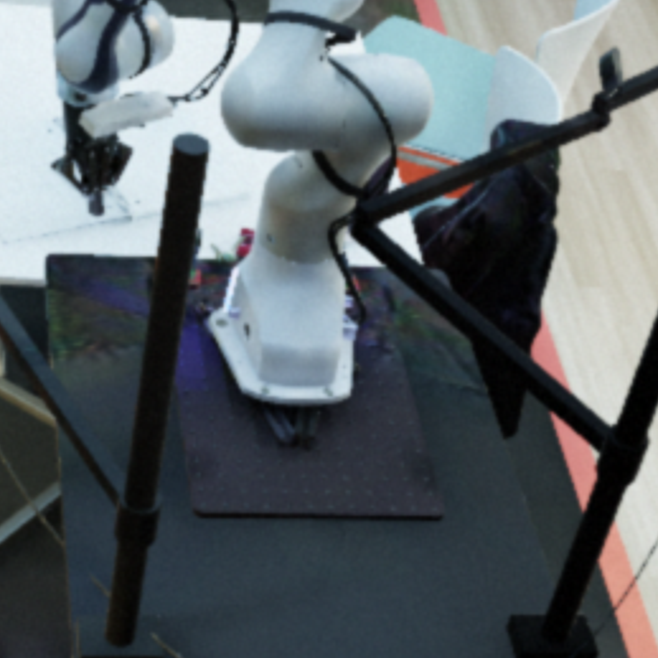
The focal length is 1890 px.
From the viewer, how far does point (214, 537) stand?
85.30 inches

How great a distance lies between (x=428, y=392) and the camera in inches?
96.02

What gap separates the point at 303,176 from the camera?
225.6cm

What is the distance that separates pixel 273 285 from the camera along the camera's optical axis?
2304 mm

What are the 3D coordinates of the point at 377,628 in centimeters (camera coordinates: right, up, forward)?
(5.4, -33.5, 209.9)

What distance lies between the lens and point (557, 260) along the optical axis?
4233mm

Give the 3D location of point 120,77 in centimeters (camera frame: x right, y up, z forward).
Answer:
(-27.5, 33.1, 250.5)

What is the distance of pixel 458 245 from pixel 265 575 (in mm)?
980

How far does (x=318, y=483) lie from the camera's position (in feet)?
7.401

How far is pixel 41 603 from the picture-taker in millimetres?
3150

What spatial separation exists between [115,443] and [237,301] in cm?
24.5

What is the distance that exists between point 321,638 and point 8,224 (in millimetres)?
940

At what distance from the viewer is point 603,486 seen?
1955 millimetres

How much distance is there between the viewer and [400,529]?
2.230 metres

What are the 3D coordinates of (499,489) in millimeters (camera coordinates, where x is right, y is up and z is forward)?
(209, -197, 2317)
